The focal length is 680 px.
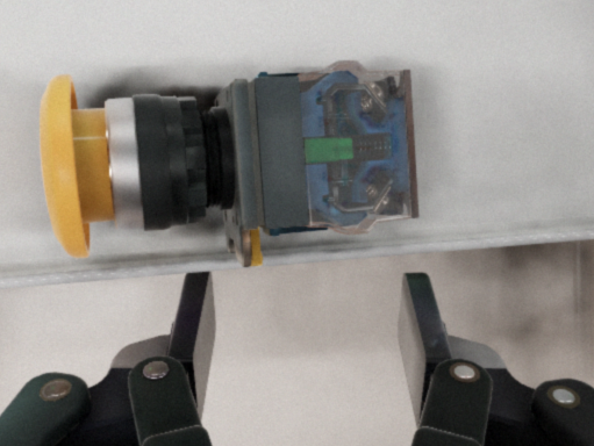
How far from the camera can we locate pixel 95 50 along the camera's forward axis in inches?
6.49

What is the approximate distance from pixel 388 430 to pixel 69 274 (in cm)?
14.9

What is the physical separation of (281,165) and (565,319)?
6.72 inches

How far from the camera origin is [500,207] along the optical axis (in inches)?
7.29

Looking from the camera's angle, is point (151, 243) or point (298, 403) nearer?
point (151, 243)

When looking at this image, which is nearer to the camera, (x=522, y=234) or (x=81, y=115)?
(x=81, y=115)

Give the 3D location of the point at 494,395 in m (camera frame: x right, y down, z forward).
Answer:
(0.042, 0.036, 0.144)

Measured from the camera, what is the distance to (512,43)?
0.598 ft

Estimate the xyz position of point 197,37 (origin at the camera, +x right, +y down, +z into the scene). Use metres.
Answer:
(-0.025, -0.046, 0.169)

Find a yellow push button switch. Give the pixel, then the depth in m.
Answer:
(136, 172), 0.135 m

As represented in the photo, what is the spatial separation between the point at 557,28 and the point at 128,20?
0.370 feet

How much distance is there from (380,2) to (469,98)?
34 millimetres

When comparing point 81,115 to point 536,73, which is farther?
point 536,73

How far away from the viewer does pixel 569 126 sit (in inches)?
7.34

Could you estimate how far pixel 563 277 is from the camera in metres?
0.26

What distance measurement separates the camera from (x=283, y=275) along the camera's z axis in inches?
9.69

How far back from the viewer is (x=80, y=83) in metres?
0.17

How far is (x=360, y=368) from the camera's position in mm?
254
